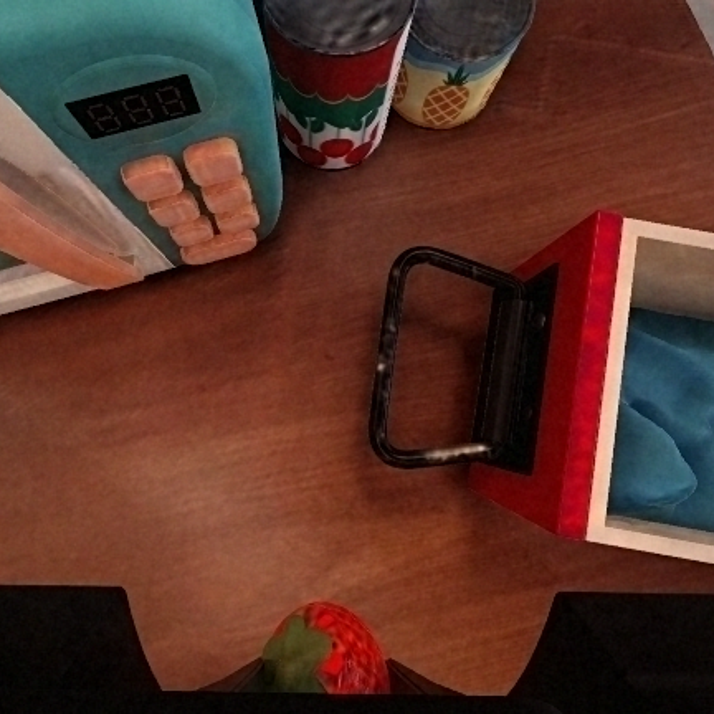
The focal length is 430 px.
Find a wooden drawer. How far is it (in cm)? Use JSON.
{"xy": [537, 430], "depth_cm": 16.3}
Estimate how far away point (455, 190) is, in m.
0.242
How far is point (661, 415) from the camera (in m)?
0.184
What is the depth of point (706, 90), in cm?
25.1
